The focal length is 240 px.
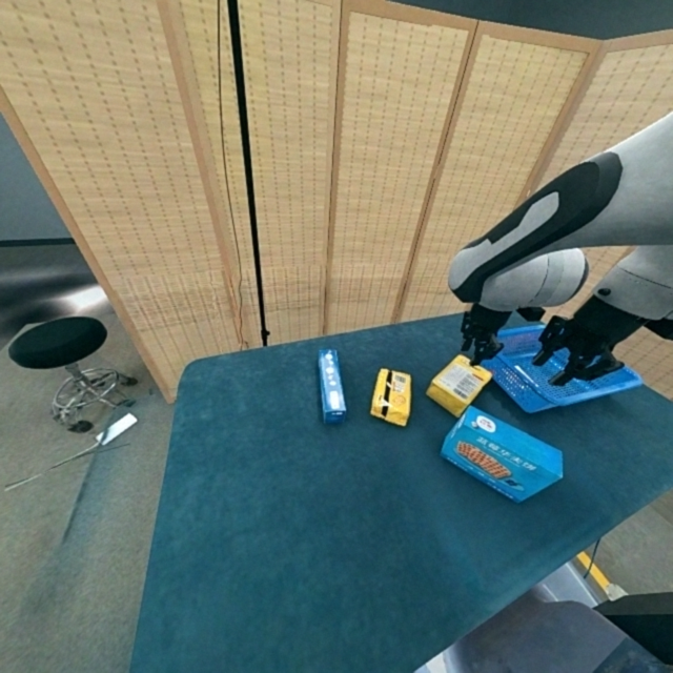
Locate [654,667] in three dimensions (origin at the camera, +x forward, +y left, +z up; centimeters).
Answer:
(39.8, -53.5, -55.6)

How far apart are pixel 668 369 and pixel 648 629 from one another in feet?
3.976

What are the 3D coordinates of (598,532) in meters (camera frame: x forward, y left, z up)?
(0.454, -0.504, -0.377)

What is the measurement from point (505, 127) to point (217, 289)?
1517 millimetres

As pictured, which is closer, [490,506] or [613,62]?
[490,506]

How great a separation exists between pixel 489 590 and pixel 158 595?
0.518 meters

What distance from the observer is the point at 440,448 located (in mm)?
560

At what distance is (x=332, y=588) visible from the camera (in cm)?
37.4

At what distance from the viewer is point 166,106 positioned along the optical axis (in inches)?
30.29

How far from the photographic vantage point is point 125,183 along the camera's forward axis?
2.734 feet

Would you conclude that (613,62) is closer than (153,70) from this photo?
No

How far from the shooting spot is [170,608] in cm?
34.8

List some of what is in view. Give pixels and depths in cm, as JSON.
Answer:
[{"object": "yellow snack bag", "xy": [385, 393], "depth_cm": 61.0}, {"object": "white power strip", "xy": [104, 436], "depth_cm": 127.5}, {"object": "long blue box", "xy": [329, 399], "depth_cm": 58.3}, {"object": "stool", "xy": [69, 334], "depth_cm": 113.6}, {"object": "blue cookie box", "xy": [519, 459], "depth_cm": 42.6}]

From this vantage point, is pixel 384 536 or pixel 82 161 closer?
pixel 384 536

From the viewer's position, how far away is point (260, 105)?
843 millimetres

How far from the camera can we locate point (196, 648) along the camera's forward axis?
32.2 centimetres

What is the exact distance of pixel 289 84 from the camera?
0.836 m

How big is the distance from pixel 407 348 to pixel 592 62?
1.367 metres
